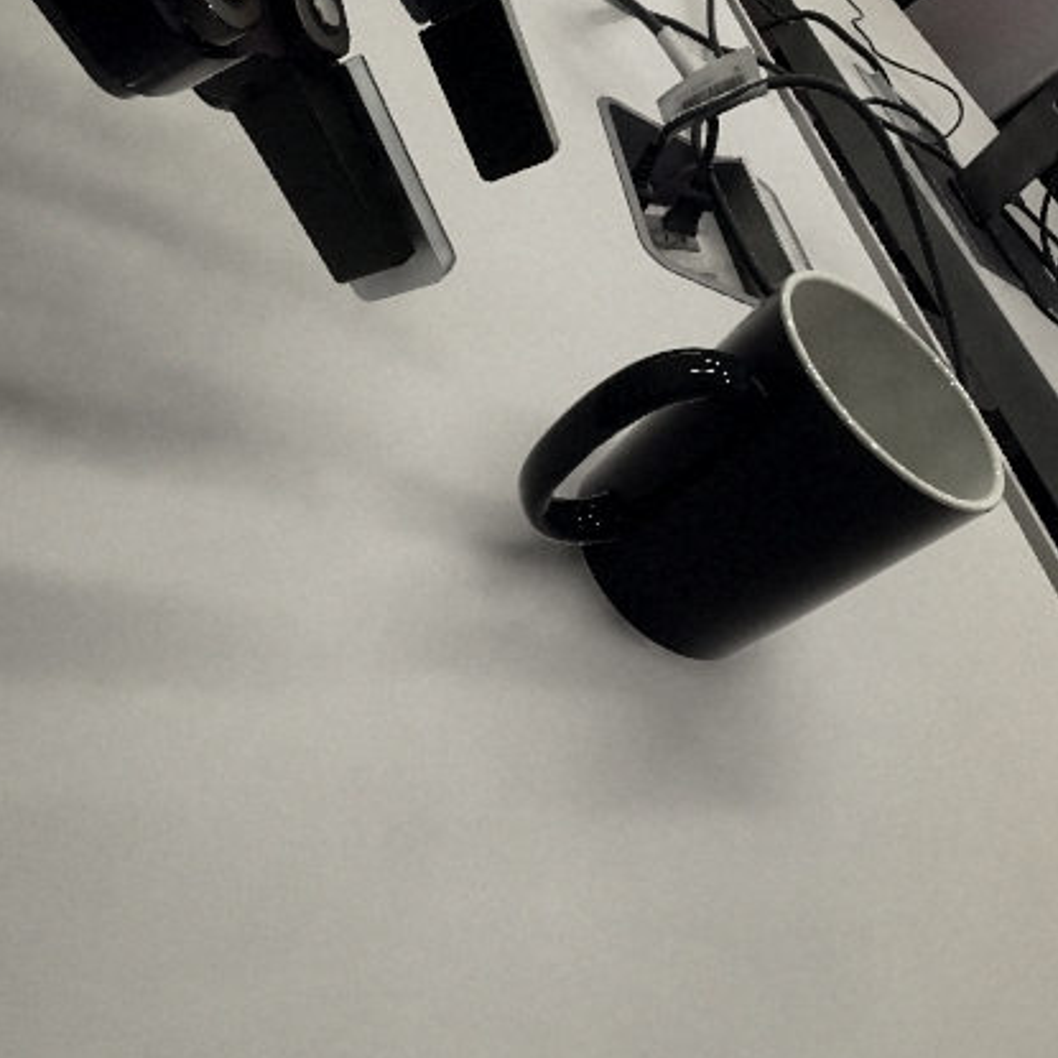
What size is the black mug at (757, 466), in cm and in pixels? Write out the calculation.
True span: about 12.5 cm
Edge pixels: (586, 564), (942, 362)
Span in the image = sqrt((942 - 586)^2 + (564 - 362)^2) = 409 px
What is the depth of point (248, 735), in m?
0.165
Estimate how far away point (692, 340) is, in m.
0.365
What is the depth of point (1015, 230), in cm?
86.0
